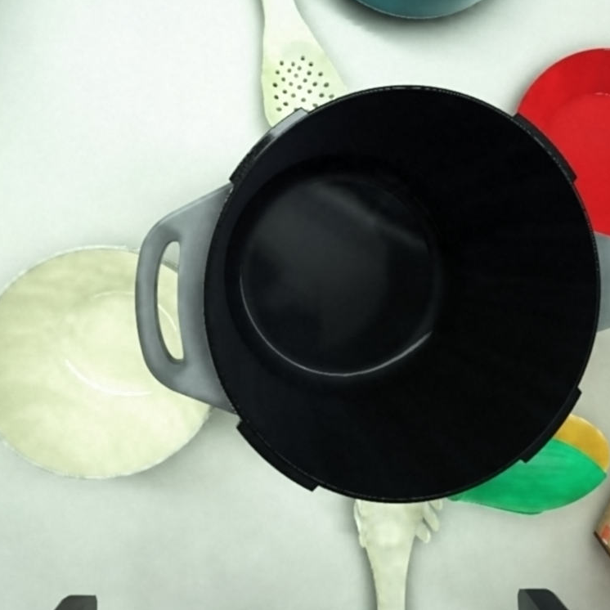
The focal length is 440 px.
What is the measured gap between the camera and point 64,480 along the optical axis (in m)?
0.205

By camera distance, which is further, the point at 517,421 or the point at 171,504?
the point at 171,504

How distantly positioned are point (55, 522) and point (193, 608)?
73 mm

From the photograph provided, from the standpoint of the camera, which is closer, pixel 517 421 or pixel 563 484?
pixel 517 421

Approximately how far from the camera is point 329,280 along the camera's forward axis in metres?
0.197

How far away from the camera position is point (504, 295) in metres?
0.171

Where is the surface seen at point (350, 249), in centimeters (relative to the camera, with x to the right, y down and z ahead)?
(2.0, -2.7, 19.7)

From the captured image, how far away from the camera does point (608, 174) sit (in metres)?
0.210

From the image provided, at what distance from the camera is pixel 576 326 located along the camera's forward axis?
0.138 m

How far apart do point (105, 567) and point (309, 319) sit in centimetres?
14.3

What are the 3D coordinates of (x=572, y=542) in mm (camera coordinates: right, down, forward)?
(130, 112, 233)

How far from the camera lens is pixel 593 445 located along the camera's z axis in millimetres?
194

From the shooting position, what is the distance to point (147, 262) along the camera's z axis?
0.112 m

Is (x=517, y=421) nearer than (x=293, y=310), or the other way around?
(x=517, y=421)

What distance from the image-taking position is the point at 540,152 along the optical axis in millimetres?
123

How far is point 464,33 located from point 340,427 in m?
0.189

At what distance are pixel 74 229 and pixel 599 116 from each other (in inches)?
10.02
